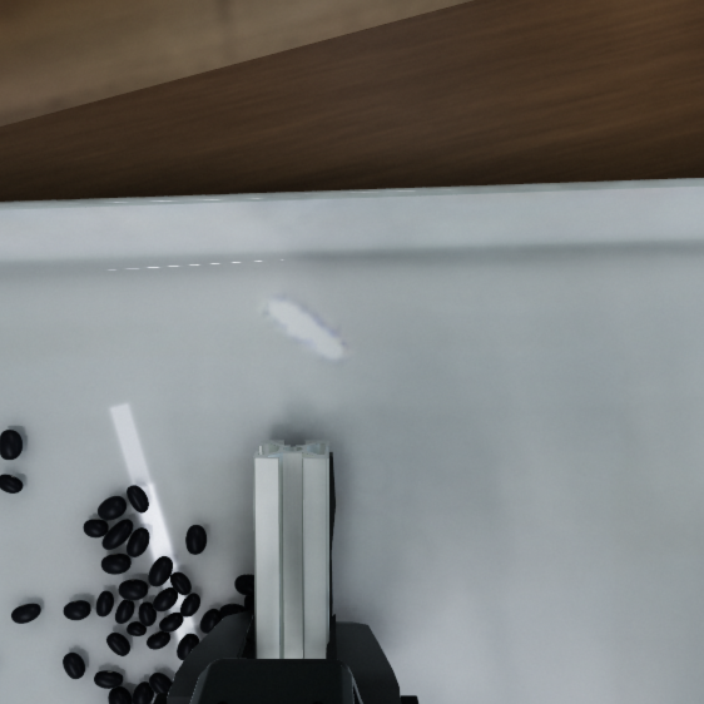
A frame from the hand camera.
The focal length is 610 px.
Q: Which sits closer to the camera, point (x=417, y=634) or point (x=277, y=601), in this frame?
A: point (x=277, y=601)
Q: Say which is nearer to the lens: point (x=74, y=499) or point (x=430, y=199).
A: point (x=430, y=199)
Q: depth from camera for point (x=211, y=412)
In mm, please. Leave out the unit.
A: 178
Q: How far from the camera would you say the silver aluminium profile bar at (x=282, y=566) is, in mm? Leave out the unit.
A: 163
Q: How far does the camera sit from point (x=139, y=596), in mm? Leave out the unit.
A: 178
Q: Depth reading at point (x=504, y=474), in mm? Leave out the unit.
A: 183
